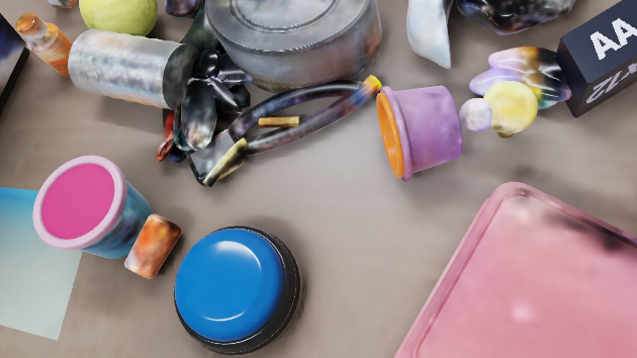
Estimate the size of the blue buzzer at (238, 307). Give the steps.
Actual span ~ 8.2 cm
Edge pixels: (238, 225), (238, 355)
Apparent span = 355 - 225 = 130 px
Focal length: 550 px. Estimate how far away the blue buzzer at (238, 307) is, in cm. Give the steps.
Distance from the camera = focal length * actual span / apparent span = 550 * 8.2 / 130 = 34.7 cm
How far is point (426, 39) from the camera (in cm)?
41.5
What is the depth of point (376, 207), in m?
0.40
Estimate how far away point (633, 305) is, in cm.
28.0
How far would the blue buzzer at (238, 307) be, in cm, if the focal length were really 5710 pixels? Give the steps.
Distance from the camera = focal length * actual span / apparent span = 5710 * 8.2 / 130 = 360.2 cm
